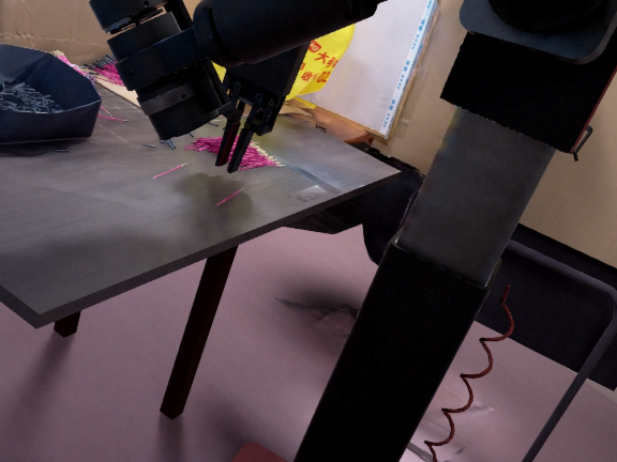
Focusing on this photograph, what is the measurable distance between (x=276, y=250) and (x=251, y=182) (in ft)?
4.910

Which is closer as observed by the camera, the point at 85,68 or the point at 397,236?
the point at 397,236

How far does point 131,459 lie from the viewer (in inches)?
56.58

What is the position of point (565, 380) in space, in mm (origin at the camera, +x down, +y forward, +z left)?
(533, 2370, -916)

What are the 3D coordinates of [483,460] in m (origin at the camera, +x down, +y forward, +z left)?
(0.631, 1.826, -0.481)

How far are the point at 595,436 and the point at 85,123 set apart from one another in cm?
188.3

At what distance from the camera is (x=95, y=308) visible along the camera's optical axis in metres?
1.849

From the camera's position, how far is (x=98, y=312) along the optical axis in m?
1.836

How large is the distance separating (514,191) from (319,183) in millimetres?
346

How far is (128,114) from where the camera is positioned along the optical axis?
3.597 ft

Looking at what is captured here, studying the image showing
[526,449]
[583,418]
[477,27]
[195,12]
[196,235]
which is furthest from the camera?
[583,418]

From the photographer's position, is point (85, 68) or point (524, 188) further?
point (85, 68)

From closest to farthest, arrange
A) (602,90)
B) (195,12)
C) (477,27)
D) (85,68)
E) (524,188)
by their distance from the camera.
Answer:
(195,12) < (477,27) < (602,90) < (524,188) < (85,68)

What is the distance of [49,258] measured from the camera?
26.48 inches

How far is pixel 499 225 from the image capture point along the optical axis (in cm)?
90.0

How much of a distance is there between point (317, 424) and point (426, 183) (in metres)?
0.449

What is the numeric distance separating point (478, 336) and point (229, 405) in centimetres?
112.0

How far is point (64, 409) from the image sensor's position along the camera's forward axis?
59.00 inches

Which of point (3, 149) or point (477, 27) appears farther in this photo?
point (3, 149)

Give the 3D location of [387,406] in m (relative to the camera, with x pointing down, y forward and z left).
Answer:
(0.275, 1.039, -0.123)

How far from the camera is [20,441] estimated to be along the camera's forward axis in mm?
1385

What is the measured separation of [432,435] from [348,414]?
2.848 feet

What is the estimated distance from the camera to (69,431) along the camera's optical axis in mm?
1448
